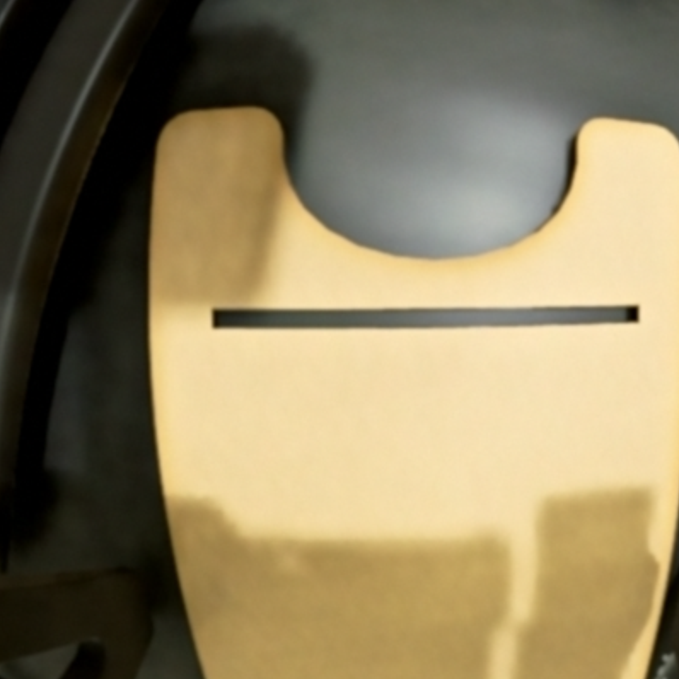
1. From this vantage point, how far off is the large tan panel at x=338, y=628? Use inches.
I'd estimate 2.9 in.
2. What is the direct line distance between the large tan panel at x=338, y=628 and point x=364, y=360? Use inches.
approx 1.8 in
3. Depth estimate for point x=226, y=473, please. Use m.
Maybe 0.072 m.
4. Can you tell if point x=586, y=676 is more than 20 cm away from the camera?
no
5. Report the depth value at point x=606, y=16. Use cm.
That's 6.5 cm.
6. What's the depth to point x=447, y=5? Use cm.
Estimated at 6.7 cm.
